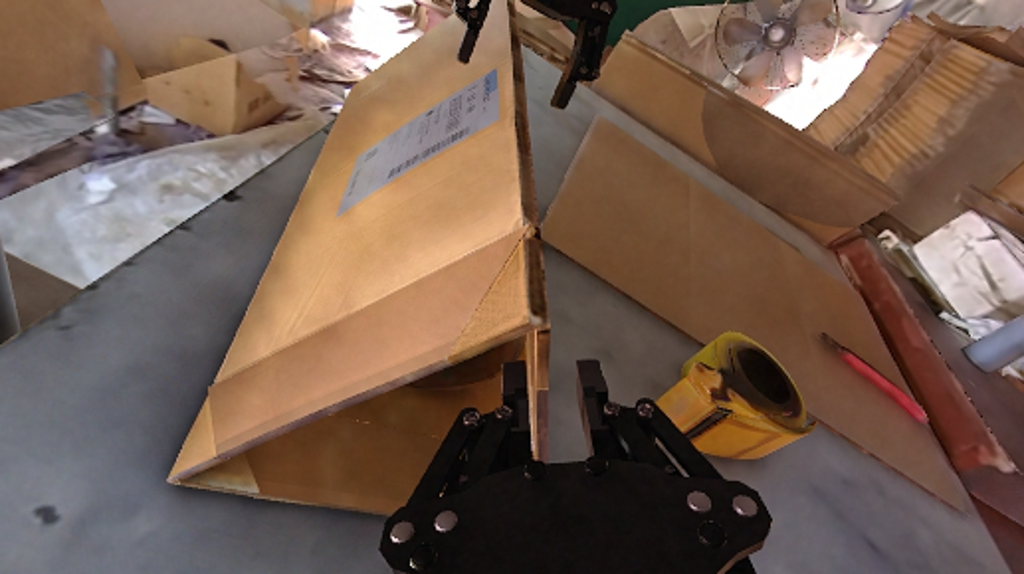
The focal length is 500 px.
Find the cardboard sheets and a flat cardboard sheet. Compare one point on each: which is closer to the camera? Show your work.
Cardboard sheets: at (735, 135), depth: about 101.4 cm
Flat cardboard sheet: at (698, 250), depth: about 74.9 cm
Compare the depths: 74.9 < 101.4
Answer: flat cardboard sheet
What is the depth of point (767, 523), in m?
0.11
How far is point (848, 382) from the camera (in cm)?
70.3
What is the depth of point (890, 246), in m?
1.11
